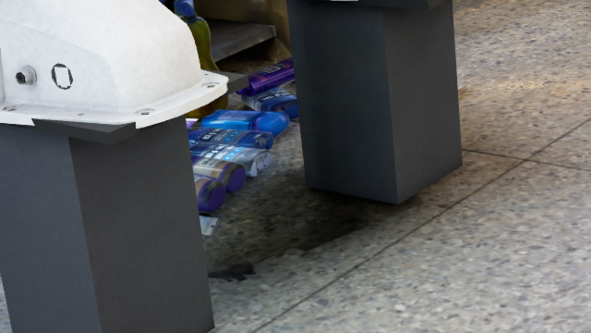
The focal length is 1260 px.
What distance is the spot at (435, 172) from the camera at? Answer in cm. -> 154 cm
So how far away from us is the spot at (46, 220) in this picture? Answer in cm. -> 115 cm
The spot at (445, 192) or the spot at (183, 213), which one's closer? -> The spot at (183, 213)
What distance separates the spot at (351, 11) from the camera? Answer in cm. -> 144 cm
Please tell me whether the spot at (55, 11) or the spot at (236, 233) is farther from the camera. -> The spot at (236, 233)
